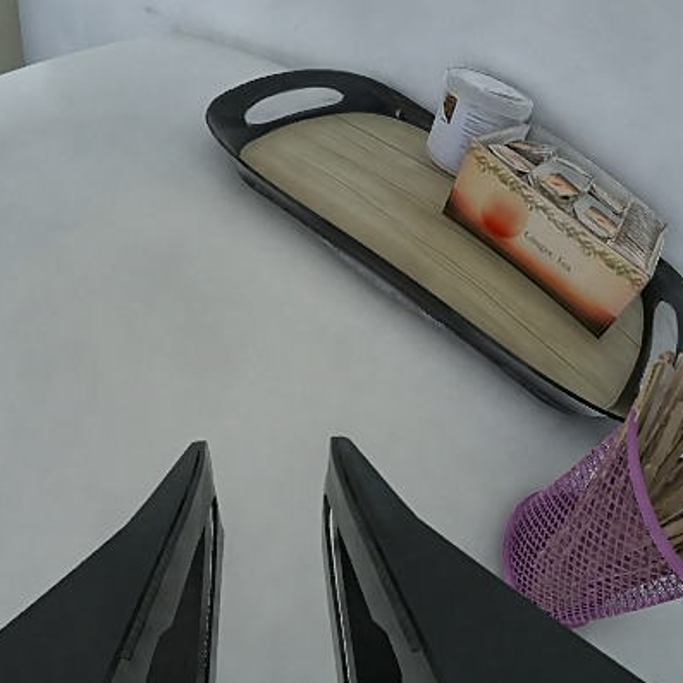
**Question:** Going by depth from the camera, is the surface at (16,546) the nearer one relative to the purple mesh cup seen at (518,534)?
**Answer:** yes

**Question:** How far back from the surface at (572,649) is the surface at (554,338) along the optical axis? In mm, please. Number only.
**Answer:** 279

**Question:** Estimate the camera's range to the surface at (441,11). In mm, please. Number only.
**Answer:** 410

